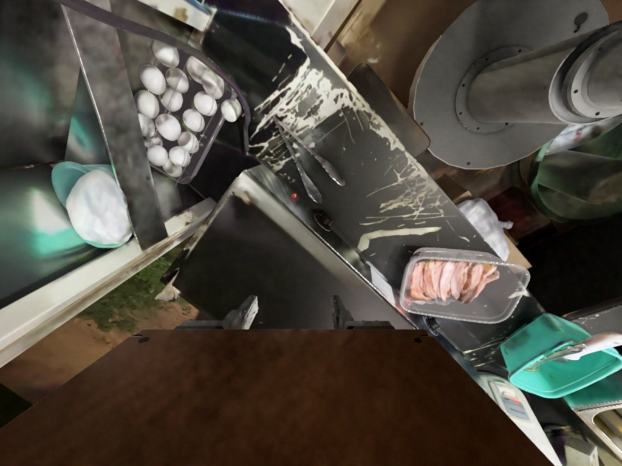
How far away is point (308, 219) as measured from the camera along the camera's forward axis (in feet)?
1.668

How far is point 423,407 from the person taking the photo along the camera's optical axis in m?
0.073

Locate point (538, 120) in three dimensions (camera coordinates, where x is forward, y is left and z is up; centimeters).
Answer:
(52.0, -53.0, 26.2)

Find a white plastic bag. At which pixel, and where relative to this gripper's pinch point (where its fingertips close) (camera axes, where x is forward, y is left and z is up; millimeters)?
[99,209], offset (127, 297, 100)

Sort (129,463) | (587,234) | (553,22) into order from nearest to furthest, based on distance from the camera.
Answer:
(129,463) → (553,22) → (587,234)

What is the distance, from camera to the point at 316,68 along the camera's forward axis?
0.434 metres

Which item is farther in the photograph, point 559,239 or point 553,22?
point 559,239

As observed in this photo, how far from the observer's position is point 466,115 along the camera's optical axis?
0.809m

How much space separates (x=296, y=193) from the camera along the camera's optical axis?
56.6cm

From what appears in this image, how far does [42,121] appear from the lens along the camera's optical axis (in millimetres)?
361

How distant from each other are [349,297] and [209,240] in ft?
1.178

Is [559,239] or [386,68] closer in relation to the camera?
[386,68]

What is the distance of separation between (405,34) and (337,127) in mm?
932

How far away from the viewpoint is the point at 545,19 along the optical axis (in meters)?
0.669

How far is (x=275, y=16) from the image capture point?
16.18 inches

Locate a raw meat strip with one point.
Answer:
(473,274)

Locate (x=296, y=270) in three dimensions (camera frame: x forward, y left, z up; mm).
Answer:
(522, 35, -89)

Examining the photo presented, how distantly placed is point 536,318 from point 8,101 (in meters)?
1.113

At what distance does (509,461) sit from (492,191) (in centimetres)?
152.3
